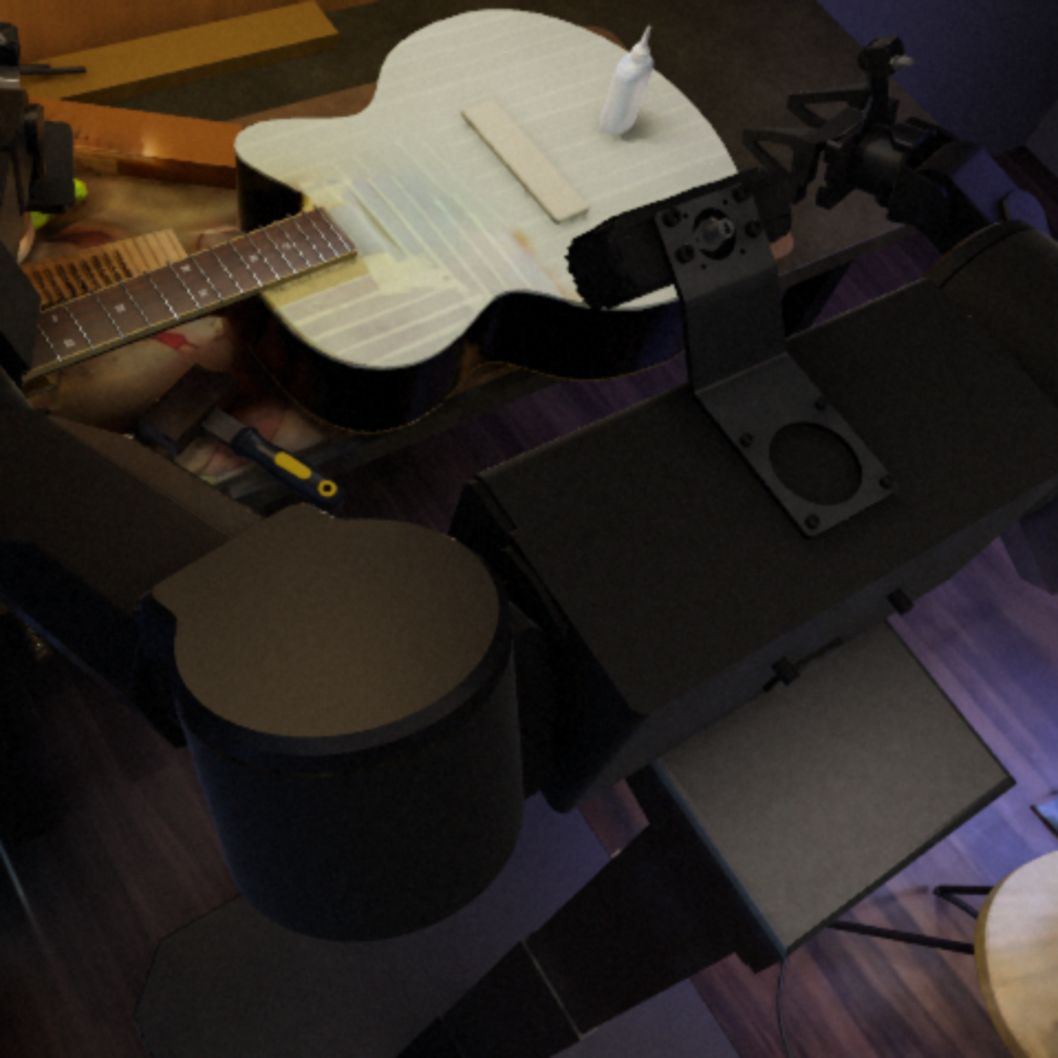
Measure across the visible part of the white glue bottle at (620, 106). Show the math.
Physical size ≈ 7.2 cm
Edges: (612, 133), (635, 64)
Size in the image = √((635 - 612)² + (133 - 64)²) = 73 px
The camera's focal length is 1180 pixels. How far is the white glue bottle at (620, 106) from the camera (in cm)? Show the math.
Depth = focal length · physical size / size in the image = 1180 · 7.2 / 73 = 116.4 cm
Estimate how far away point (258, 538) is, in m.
0.449
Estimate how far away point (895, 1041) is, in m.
1.777
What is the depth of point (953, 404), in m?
0.514
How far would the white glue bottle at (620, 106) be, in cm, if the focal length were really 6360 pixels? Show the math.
Depth = focal length · physical size / size in the image = 6360 · 7.2 / 73 = 627.3 cm
